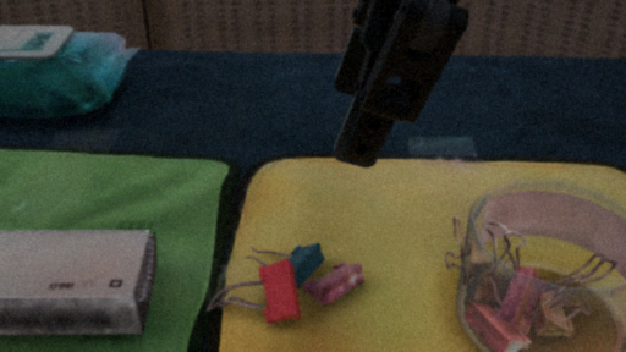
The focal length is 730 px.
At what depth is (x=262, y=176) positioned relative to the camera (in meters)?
0.53

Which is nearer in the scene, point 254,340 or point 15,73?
point 254,340

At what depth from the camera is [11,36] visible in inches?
23.96

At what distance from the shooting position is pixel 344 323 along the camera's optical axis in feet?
1.34

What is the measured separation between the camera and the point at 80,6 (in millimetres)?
1253

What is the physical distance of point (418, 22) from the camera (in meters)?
0.28

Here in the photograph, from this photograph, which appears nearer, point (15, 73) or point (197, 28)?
point (15, 73)

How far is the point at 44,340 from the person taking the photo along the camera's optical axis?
0.40 m

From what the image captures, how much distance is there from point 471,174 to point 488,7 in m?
0.69

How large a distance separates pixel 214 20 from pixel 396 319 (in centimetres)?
95.4

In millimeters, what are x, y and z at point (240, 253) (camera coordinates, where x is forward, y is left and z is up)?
(456, 46, -49)

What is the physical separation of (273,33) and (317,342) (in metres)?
0.93

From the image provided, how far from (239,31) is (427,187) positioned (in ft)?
2.71

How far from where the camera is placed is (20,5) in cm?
122.8

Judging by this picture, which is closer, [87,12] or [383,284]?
[383,284]

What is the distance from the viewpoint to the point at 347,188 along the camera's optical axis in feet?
1.69

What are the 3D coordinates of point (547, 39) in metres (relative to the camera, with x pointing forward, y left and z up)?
(1.141, -0.368, 0.214)
